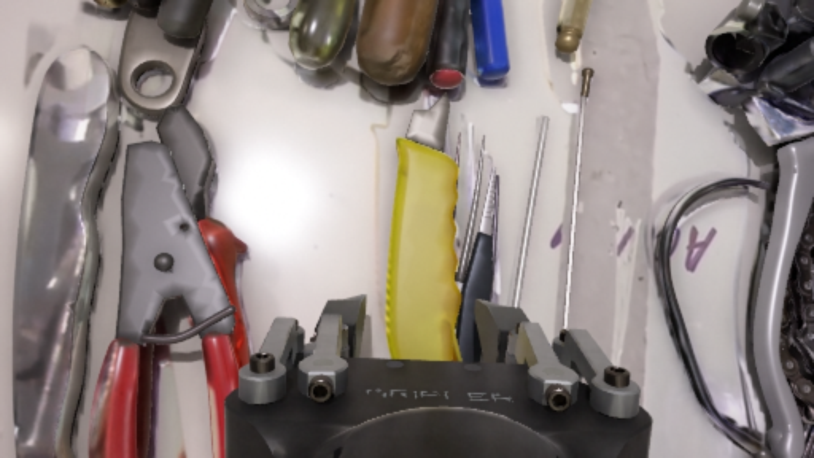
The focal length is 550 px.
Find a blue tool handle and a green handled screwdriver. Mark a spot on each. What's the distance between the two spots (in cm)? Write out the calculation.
Blue tool handle: pixel (496, 43), depth ≈ 27.2 cm
Green handled screwdriver: pixel (315, 19), depth ≈ 25.0 cm
Gap in the image plane ≈ 8.7 cm
Depth gap = 27.2 - 25.0 = 2.2 cm
Straight-line distance = sqrt(gap in the image plane^2 + depth gap^2) = sqrt(8.7^2 + 2.2^2) = 9.0 cm
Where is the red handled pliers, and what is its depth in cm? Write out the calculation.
Location: (178, 252)
Edge pixels: (119, 298), (233, 314)
Size in the image = sqrt((233 - 119)^2 + (314 - 298)^2) = 115 px
Actual size ≈ 4.5 cm
Distance from the camera = focal length * actual size / size in the image = 550 * 4.5 / 115 = 21.5 cm
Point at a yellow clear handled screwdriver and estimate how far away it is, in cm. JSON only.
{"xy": [574, 31], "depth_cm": 28.5}
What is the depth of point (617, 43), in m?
0.30
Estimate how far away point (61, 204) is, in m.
0.23
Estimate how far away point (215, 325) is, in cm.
22.1
